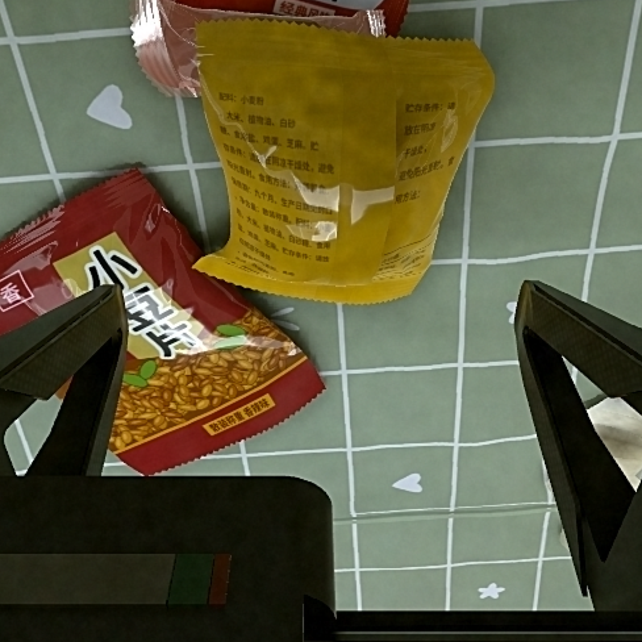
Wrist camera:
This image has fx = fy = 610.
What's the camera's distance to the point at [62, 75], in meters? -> 0.193 meters
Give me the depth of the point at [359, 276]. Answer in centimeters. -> 19.7 centimeters
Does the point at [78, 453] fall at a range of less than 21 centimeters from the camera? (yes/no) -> yes
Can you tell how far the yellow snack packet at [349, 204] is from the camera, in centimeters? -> 17.6 centimeters
